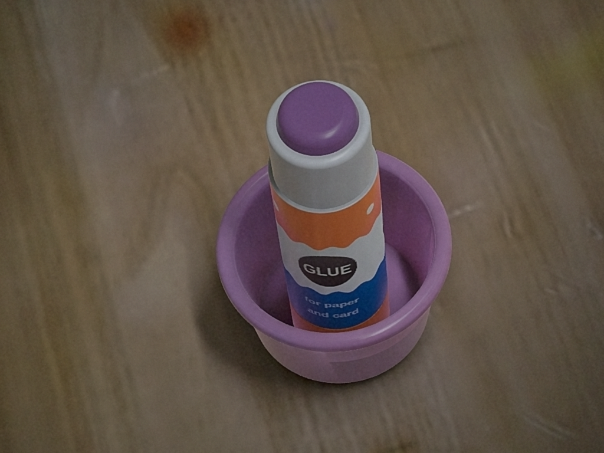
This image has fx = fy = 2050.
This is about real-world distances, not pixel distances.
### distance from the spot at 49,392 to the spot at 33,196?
65mm

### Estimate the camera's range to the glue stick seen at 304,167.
486mm

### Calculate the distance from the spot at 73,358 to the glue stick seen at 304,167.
124mm

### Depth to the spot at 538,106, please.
610mm

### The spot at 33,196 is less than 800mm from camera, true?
Yes

